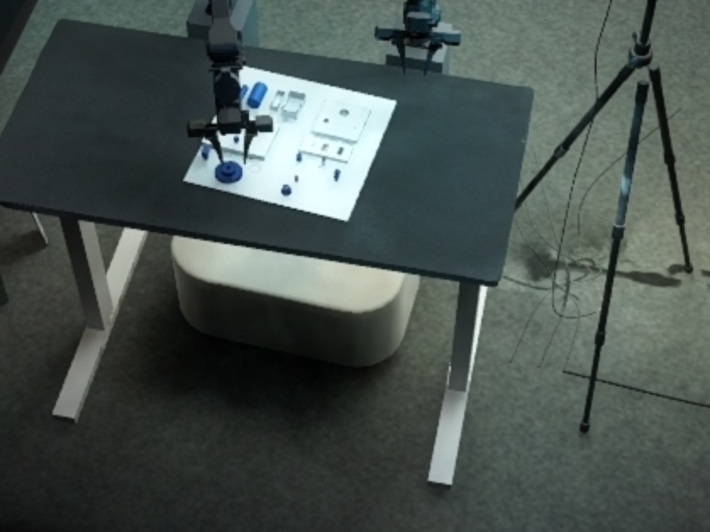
- pixel (7, 505) z-depth: 12 feet
- the light stand at pixel (637, 51) z-depth: 10 feet
- pixel (388, 421) z-depth: 12 feet
- pixel (226, 129) z-depth: 10 feet
- pixel (236, 482) z-depth: 12 feet
- pixel (560, 317) z-depth: 13 feet
- sensor-to-pixel (597, 143) distance: 14 feet
- distance from camera to pixel (671, 248): 13 feet
